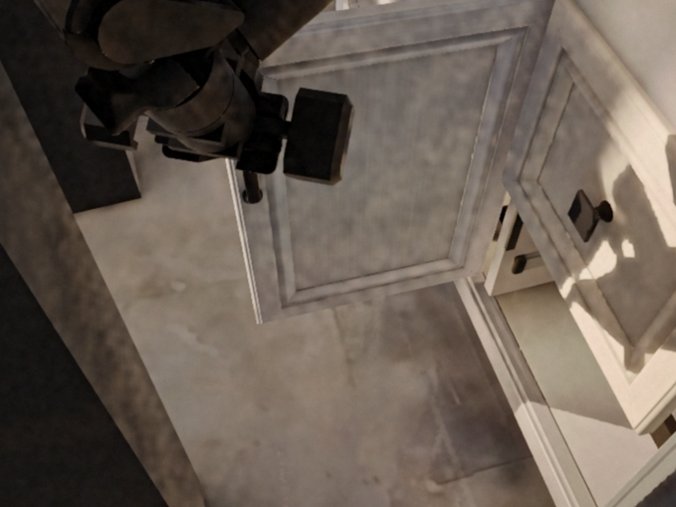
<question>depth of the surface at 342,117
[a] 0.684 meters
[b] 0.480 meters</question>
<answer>b</answer>
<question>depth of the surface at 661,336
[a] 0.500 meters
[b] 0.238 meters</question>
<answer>a</answer>
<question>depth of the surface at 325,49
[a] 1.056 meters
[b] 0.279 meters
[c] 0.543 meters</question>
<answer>c</answer>
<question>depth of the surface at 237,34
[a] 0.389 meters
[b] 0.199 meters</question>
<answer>a</answer>
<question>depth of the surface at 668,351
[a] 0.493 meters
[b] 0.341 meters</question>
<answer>a</answer>
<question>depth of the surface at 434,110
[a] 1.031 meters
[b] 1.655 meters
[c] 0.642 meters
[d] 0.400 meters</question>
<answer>c</answer>
